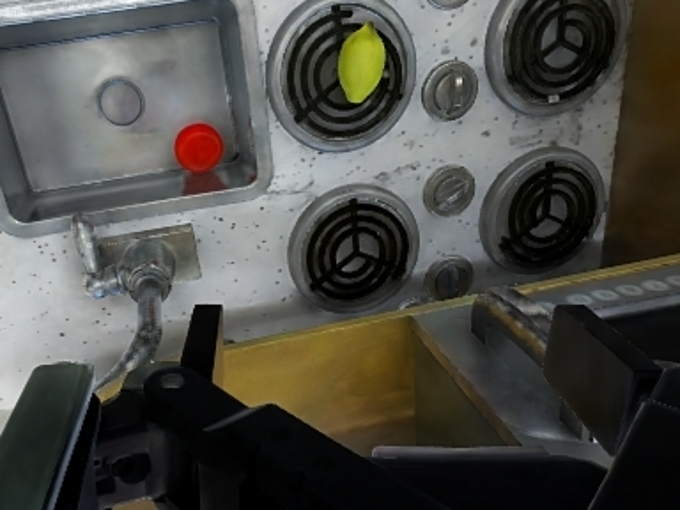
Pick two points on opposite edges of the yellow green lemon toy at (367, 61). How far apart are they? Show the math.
Real size: about 3.7 cm
Opposite edges: (338, 61), (383, 61)
Size in the image = 383 - 338 = 45 px
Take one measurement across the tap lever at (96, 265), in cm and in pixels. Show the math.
Real size: about 7.5 cm
Opposite edges: (83, 212), (104, 297)
Size in the image = sqrt((104 - 83)^2 + (297 - 212)^2) = 88 px
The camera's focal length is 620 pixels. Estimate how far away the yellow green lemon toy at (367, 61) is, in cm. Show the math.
Distance from the camera = focal length * real size / size in the image = 620 * 3.7 / 45 = 51.0 cm
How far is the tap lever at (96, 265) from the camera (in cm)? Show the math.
Distance from the camera = focal length * real size / size in the image = 620 * 7.5 / 88 = 52.8 cm
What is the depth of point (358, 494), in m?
0.080
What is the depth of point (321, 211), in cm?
58.2
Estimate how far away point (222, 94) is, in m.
0.596
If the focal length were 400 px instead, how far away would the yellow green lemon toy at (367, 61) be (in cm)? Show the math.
Distance from the camera = focal length * real size / size in the image = 400 * 3.7 / 45 = 32.9 cm
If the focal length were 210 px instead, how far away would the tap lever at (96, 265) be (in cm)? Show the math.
Distance from the camera = focal length * real size / size in the image = 210 * 7.5 / 88 = 17.9 cm
